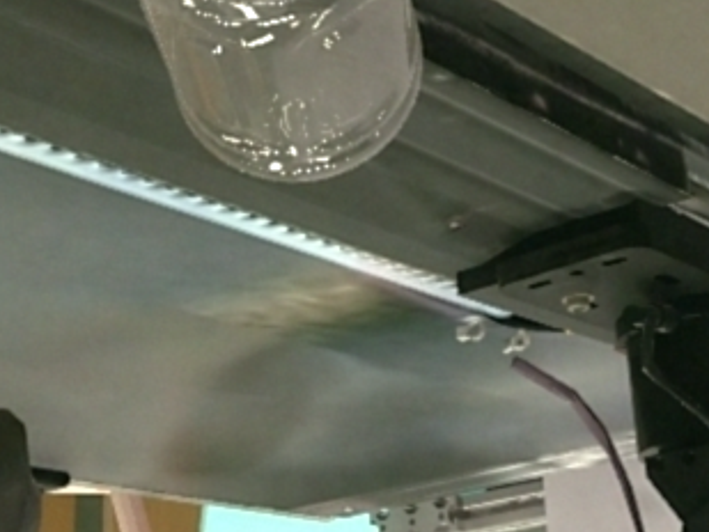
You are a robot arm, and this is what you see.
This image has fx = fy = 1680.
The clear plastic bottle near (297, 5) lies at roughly 348 mm from the camera.
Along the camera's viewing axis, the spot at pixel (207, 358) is 808 mm out.
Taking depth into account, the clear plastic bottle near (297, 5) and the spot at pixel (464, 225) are 298 mm apart.
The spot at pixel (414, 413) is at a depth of 931 mm.
